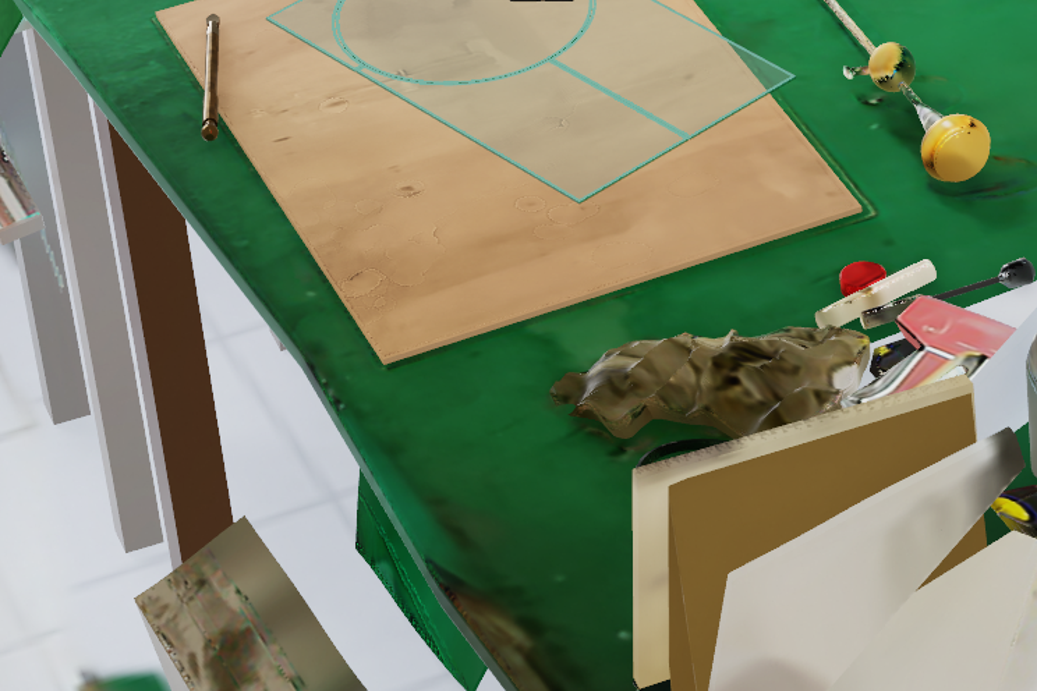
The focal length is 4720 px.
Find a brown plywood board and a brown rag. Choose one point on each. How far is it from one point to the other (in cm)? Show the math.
Brown plywood board: at (485, 257), depth ≈ 310.3 cm
Brown rag: at (758, 393), depth ≈ 294.7 cm
Gap in the image plane ≈ 19.7 cm
Depth gap = 310.3 − 294.7 = 15.6 cm
Total distance = √(gap in the image plane² + depth gap²) = √(19.7² + 15.6²) = 25.1 cm
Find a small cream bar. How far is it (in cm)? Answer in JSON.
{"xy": [927, 272], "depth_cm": 304.8}
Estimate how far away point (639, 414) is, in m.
2.953
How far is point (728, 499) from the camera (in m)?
2.620
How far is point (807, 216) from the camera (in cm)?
311.7
